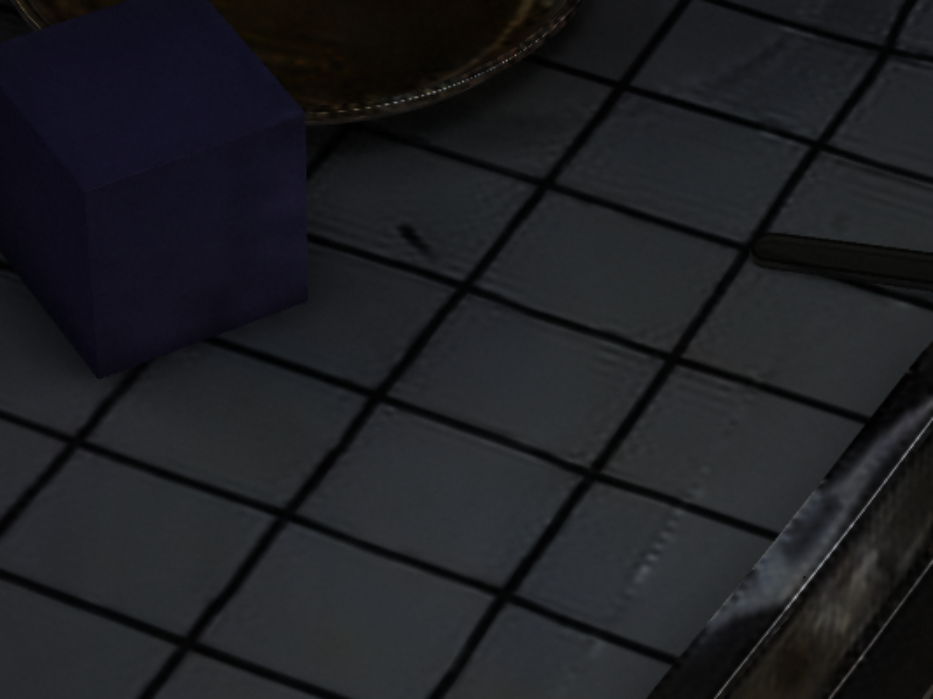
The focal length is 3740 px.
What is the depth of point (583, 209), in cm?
81.5
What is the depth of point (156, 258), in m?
0.763
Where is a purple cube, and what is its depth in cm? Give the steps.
Location: (146, 107)
Edge pixels: (92, 12), (202, 341)
Span in pixels = sqrt((202 - 92)**2 + (341 - 12)**2) = 347 px
True span ~ 7.2 cm
Distance from the camera = focal length * true span / span in pixels = 3740 * 7.2 / 347 = 77.6 cm
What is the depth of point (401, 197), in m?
0.818
